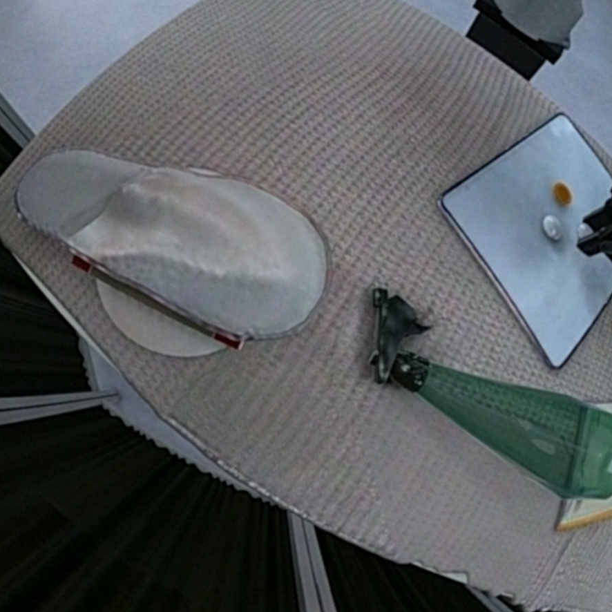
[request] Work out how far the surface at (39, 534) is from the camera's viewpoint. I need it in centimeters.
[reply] 29.6
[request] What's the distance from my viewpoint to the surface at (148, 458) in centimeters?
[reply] 71.6
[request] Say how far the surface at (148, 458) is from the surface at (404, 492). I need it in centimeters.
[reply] 62.9
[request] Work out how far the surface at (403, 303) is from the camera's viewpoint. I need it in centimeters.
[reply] 29.7
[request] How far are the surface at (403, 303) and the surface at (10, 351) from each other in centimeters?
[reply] 69.7
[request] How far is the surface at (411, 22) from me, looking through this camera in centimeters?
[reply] 38.6
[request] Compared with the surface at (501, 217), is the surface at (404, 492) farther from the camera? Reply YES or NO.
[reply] NO.
